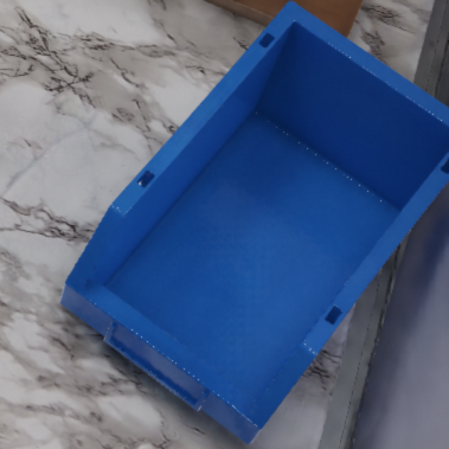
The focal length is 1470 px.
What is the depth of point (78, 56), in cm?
107.3
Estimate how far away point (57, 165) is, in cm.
103.3
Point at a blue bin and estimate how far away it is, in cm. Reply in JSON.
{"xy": [154, 276], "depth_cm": 100.3}
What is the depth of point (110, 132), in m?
1.050
